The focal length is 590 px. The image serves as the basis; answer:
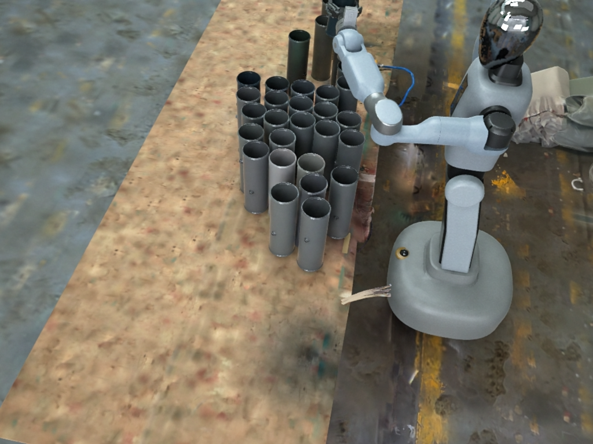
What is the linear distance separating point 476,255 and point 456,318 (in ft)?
1.01

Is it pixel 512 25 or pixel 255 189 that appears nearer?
pixel 512 25

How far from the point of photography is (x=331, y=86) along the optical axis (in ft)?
6.99

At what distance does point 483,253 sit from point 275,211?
1358 mm

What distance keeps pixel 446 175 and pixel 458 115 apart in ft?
1.12

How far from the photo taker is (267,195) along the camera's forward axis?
80.62 inches

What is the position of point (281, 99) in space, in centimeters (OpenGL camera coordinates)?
(-5.5, 44.2, -211.8)

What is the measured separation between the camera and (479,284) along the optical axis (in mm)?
2649

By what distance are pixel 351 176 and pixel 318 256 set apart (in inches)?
10.96

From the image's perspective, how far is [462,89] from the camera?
2.00 meters

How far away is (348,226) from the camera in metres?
2.00

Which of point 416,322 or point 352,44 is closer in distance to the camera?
point 352,44

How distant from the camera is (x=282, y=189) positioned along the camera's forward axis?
1.83 meters

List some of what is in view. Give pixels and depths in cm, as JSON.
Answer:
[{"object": "grey cylinder", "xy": [340, 205], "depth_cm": 188.9}]

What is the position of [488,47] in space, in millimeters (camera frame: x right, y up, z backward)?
(593, 539, -1822)

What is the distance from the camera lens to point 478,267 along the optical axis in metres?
2.62

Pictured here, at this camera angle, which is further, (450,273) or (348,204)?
(450,273)

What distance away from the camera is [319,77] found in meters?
2.57
